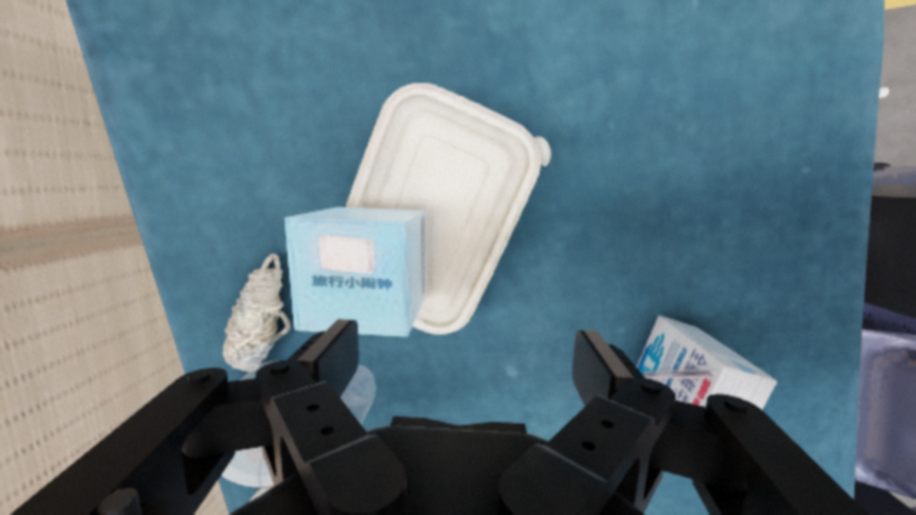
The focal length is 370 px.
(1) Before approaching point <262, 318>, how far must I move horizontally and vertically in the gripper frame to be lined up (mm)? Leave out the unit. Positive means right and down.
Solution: [-198, 65]
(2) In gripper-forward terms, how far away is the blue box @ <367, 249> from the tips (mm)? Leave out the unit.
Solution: 69
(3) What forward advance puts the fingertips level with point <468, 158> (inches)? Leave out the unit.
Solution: 6.0
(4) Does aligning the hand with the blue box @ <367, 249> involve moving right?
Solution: No
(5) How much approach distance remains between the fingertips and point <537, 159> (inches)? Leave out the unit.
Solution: 6.2
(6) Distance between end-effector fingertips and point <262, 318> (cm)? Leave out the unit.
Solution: 27.7
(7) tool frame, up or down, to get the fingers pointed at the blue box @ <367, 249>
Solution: up
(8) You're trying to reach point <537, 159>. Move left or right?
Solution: right
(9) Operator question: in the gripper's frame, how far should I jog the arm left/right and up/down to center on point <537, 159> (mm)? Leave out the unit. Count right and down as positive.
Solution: [51, -79]
